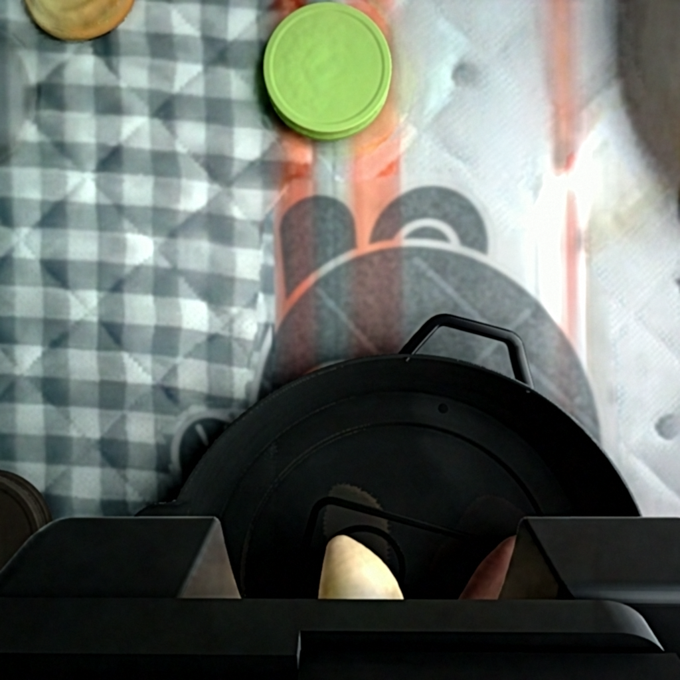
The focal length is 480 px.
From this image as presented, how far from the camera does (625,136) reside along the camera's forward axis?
6.60 inches

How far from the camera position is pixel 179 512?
15.3 centimetres

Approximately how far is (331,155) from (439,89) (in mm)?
44

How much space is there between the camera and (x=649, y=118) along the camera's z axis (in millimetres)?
168

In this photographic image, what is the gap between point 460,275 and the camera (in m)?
0.169

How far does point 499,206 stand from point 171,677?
0.165 meters

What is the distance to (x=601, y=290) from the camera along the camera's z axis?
16.8 centimetres

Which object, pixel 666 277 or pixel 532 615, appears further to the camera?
pixel 666 277

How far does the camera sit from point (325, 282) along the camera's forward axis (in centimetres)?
16.8

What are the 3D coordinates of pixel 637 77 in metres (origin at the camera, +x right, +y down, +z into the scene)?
(0.103, -0.091, 0.167)

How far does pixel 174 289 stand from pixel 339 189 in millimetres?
67

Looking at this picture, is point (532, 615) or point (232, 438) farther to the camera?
point (232, 438)

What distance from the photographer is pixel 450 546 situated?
0.167 m

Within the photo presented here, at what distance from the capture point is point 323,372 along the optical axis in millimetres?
148

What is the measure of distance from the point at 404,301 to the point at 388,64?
0.079 m

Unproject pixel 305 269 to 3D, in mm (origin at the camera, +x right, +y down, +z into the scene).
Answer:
(-12, -25, 168)

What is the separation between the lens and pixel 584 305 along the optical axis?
0.551 ft

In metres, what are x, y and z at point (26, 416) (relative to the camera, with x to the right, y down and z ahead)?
(-0.111, 0.027, 0.171)

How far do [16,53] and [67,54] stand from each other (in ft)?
0.058

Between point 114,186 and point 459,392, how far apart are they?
13.8 centimetres
